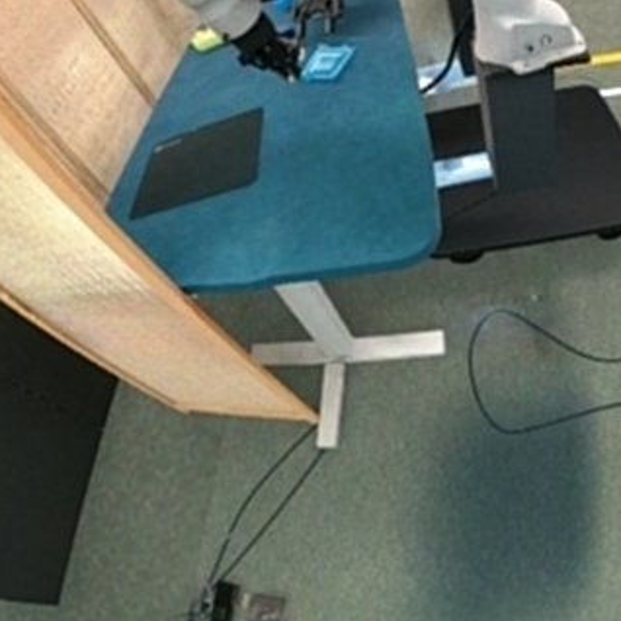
<question>How far from pixel (92,110) is the folding screen located at (57,41)? In millimeters, please.</question>
<answer>253</answer>
<question>What's the camera depth reading for the folding screen located at (57,41)? In millimeters, please.</question>
<answer>1045</answer>
<question>the depth at pixel (55,403)? In millimeters, please.</question>
<answer>1317</answer>
<question>Find the depth of pixel (79,250). In millimeters, please.</question>
<answer>633</answer>
<question>Say how far pixel (22,381) is from pixel (620,202). In millimeters, please.</question>
<answer>1822</answer>
<question>How far apart are pixel (520,233) and pixel (88,354) in real space, point to point? In millimeters, please.</question>
<answer>1176</answer>
<question>Pixel (79,250) to pixel (55,403), how far? In millimeters, please.</question>
<answer>924</answer>
